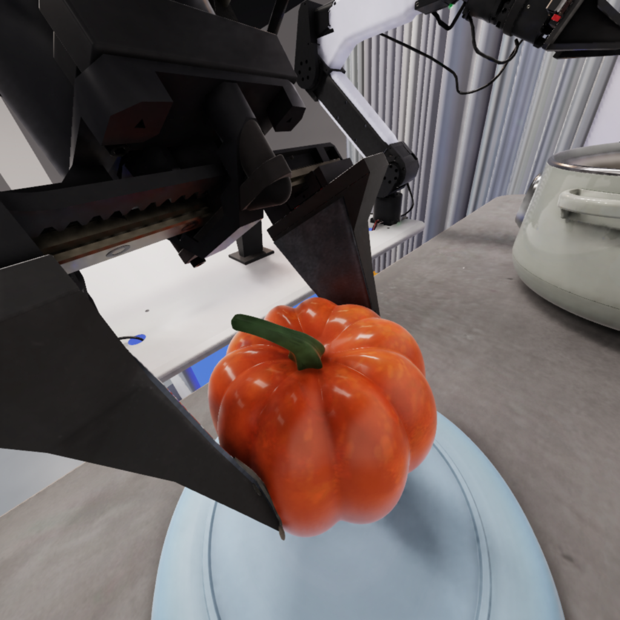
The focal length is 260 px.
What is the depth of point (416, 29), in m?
1.171
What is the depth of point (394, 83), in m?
1.321
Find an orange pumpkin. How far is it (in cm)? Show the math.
Position in the image: (350, 385)
Edges: (218, 438), (431, 389)
Apparent span = sqrt((431 - 218)^2 + (438 - 389)^2) = 219 px
Actual span: about 6.1 cm
Depth = focal length * actual span / apparent span = 260 * 6.1 / 219 = 7.2 cm
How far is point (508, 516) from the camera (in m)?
0.123
